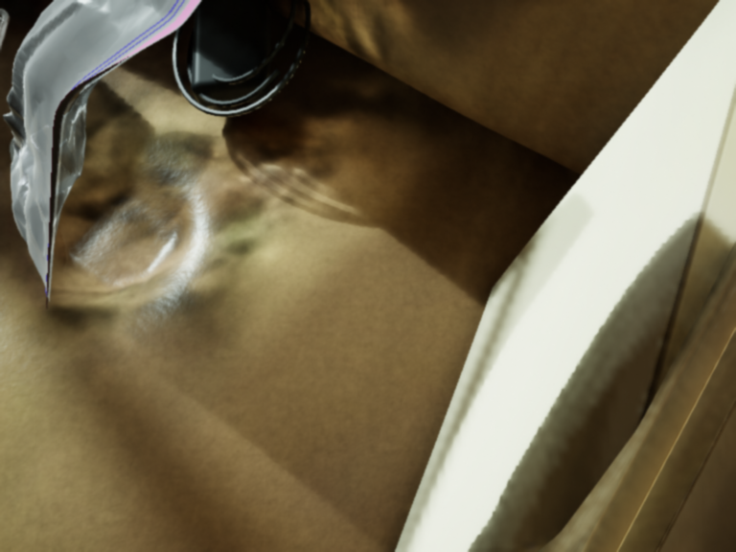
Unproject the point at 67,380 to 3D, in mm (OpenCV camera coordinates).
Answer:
(-133, 47, 350)

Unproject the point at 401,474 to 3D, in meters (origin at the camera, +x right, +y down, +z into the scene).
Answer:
(0.015, 0.091, 0.359)

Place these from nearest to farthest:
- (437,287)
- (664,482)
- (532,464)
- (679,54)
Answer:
(664,482)
(532,464)
(679,54)
(437,287)

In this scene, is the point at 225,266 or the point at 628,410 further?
the point at 225,266

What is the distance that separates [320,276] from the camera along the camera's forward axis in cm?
39.0

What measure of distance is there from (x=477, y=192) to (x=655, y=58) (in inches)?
5.21

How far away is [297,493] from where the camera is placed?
347 mm

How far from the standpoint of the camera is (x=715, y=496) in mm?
107

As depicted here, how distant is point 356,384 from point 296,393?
0.029 m

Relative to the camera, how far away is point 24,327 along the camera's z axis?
1.193 feet

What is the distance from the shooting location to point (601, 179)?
0.908 feet

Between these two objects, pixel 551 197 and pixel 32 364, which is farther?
pixel 551 197

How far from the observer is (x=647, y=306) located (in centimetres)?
17.5

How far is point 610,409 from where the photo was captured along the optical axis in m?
0.167

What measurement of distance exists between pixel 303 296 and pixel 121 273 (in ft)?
0.311

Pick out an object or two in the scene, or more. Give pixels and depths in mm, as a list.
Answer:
- clear plastic zip bag (40, 89): 336 mm

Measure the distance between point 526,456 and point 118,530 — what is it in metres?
0.194

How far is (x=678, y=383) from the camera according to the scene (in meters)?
0.115
